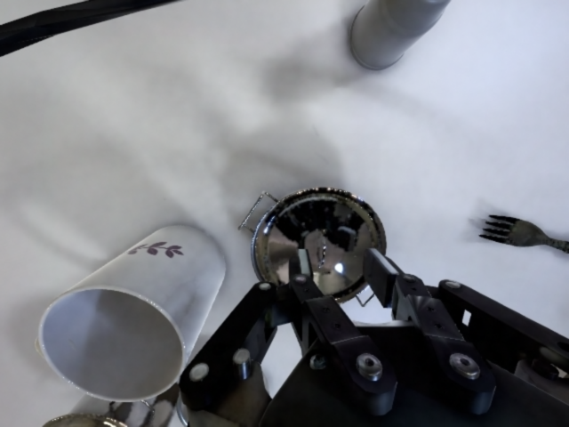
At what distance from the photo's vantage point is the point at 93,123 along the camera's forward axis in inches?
7.46

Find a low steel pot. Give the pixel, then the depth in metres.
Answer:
(258,273), 0.184 metres

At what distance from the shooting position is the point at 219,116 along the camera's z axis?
7.45 inches

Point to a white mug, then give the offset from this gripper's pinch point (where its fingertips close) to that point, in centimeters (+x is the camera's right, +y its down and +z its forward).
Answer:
(92, 337), offset (-16.6, 5.1, -0.7)

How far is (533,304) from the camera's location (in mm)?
241

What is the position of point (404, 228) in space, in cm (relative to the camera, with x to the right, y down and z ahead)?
(11.2, 1.4, 21.7)

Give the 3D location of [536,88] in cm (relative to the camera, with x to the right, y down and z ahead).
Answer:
(20.1, -10.0, 18.6)

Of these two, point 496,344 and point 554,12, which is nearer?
point 496,344

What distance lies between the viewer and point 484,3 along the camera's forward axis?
17.0cm

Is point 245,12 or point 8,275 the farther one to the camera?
point 8,275

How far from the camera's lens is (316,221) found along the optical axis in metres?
0.172

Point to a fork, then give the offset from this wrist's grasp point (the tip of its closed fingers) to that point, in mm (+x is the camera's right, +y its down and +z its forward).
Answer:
(529,237), offset (193, -11, 52)

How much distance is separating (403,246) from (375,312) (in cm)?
7.6

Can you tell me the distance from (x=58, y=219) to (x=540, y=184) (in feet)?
1.426

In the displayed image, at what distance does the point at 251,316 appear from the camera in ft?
0.306

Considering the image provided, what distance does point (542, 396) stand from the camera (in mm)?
64

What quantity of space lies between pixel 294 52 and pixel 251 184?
10.8 cm

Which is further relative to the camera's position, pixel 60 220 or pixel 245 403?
pixel 60 220

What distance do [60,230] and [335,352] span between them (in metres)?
0.265

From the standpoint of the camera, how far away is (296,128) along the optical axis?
0.631 feet
